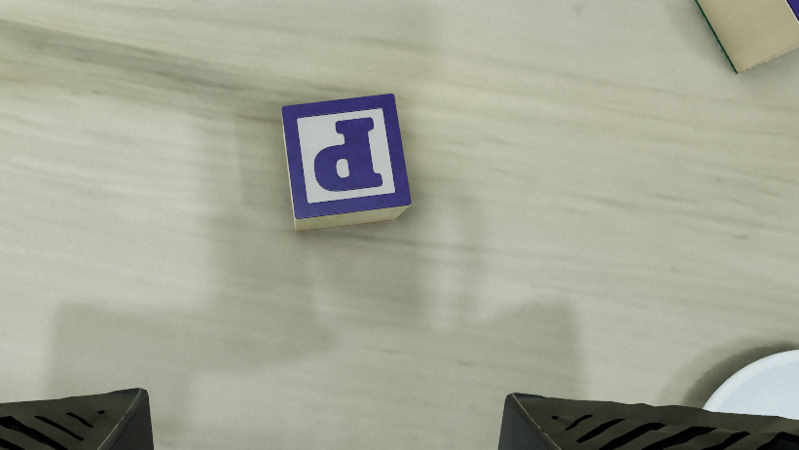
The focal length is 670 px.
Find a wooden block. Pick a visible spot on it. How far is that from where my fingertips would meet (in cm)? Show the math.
Where the fingertips would meet: at (329, 391), depth ≈ 10.1 cm
Wooden block: at (345, 141), depth ≈ 16.8 cm
Ahead = object depth - fingertip depth = 16.8 - 10.1 = 6.7 cm
Right of the fingertips ≈ 0.6 cm
Down from the fingertips ≈ -4.0 cm
Straight-line distance = √(ahead² + right² + down²) = √(6.7² + 0.6² + (-4.0)²) = 7.8 cm
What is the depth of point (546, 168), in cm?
19.9
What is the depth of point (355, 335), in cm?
18.8
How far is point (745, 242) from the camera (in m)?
0.20
